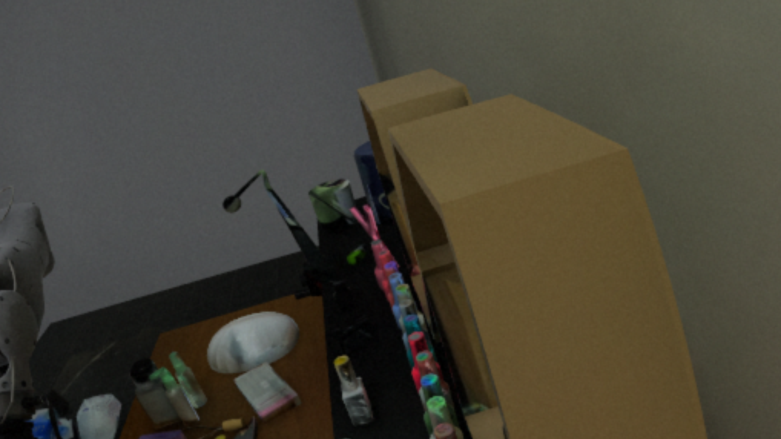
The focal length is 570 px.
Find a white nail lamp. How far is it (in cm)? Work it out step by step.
Location: (246, 332)
Opposite edges: (207, 356), (297, 326)
Size in the image = √((297 − 207)² + (356 − 326)²) = 95 px
Actual size ≈ 19.0 cm
Distance from the camera = focal length × actual size ÷ size in the image = 570 × 19.0 ÷ 95 = 114.0 cm
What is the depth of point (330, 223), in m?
1.04
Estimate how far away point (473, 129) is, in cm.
35.2
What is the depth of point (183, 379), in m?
0.94
